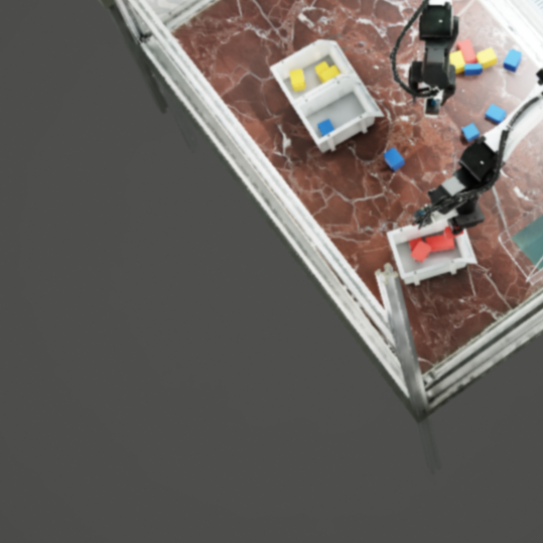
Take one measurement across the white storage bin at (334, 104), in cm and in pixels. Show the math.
Physical span ≈ 13.5 cm
Edges: (325, 87), (353, 135)
Apparent span = √((353 − 325)² + (135 − 87)²) = 56 px
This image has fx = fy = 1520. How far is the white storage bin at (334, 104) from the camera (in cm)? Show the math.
Depth = focal length × physical span / apparent span = 1520 × 13.5 / 56 = 366.4 cm
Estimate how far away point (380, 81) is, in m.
3.753
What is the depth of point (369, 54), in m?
3.782
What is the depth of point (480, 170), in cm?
323.6
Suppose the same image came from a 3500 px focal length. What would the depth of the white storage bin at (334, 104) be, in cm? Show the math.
Depth = focal length × physical span / apparent span = 3500 × 13.5 / 56 = 843.8 cm
